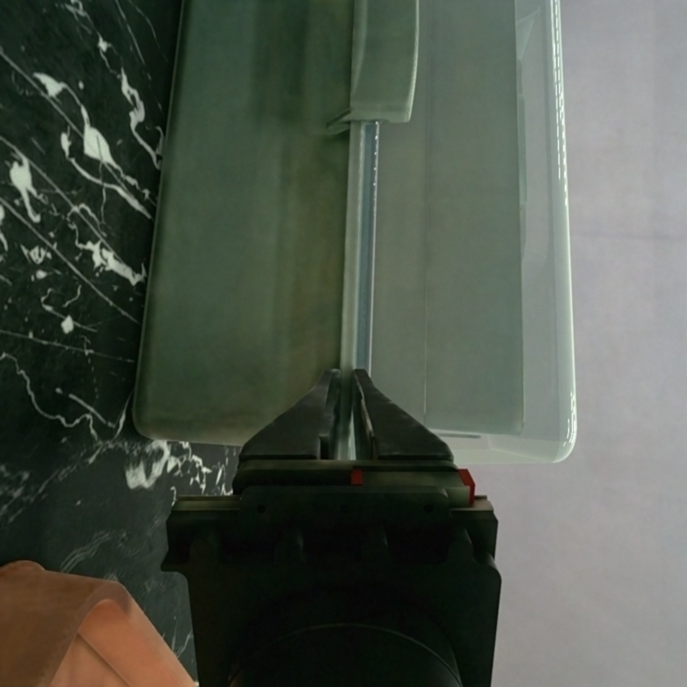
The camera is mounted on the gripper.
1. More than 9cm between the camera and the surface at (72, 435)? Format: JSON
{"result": true}
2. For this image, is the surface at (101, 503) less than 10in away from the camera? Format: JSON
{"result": true}
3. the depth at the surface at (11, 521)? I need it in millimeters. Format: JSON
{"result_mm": 165}
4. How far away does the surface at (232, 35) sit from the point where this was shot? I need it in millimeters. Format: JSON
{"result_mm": 260}
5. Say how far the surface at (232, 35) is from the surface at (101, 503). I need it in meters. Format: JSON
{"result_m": 0.253}
